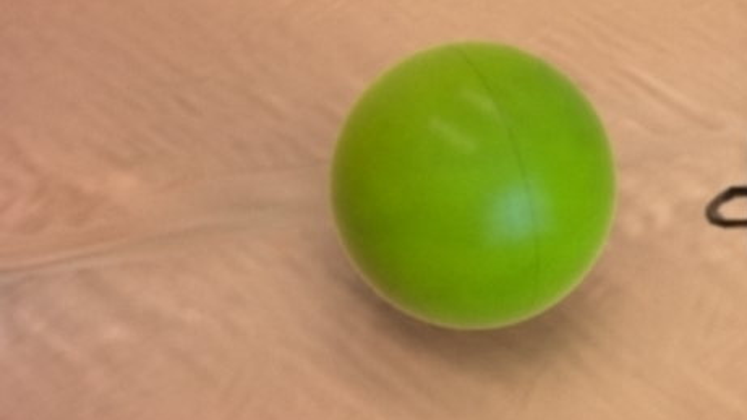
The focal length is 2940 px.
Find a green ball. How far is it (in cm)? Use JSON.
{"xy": [485, 162], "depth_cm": 60.3}
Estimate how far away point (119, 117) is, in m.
0.691
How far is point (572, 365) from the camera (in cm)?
63.6
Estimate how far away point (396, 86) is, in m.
0.615
